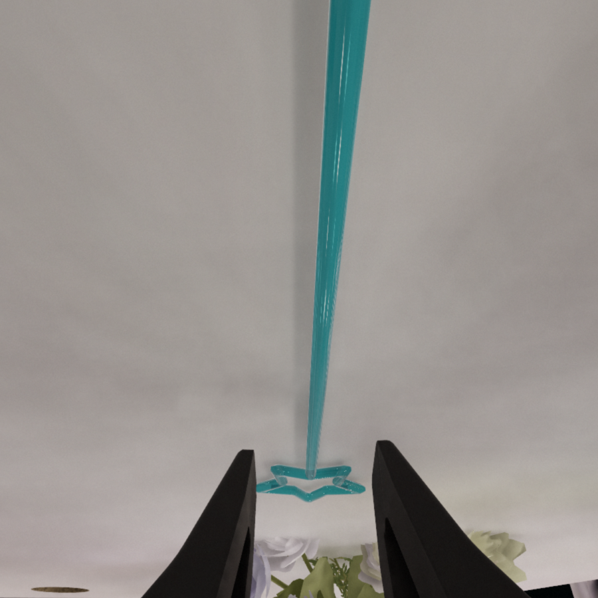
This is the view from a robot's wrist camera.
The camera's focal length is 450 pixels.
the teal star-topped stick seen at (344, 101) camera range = 50 millimetres
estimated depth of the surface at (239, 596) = 85 millimetres
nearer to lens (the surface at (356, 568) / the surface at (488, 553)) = the surface at (488, 553)
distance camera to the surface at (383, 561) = 91 millimetres
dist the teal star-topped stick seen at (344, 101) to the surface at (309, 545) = 286 millimetres
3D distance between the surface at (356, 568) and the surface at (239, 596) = 277 millimetres
